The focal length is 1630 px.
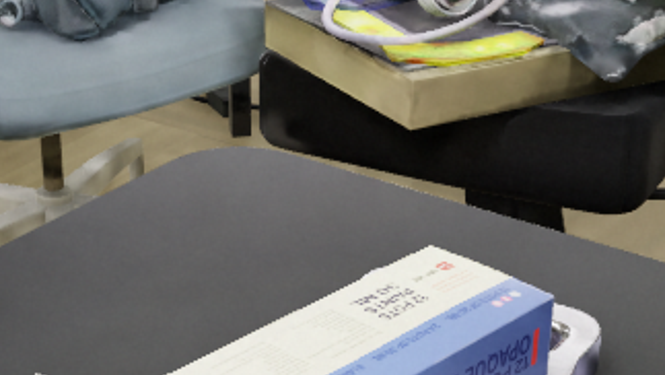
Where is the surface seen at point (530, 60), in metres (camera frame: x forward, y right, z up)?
(1.854, 0.219, 0.141)

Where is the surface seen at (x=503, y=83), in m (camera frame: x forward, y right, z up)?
(1.852, 0.189, 0.116)

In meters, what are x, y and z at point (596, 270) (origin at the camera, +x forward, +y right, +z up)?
(0.910, 0.143, -0.046)

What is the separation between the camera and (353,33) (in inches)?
72.62

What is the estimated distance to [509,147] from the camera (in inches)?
74.57

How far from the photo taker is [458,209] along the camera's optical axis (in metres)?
0.98

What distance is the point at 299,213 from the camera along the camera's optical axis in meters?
0.97

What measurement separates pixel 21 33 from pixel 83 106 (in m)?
0.14

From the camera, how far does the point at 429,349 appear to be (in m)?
0.70

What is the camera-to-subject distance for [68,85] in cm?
195.1

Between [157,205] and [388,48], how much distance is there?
90.7 centimetres

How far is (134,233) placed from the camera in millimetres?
945

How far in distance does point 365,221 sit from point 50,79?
3.445ft

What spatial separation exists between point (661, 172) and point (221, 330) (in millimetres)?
1177

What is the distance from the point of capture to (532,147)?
1881 millimetres

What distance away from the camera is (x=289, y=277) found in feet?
2.95
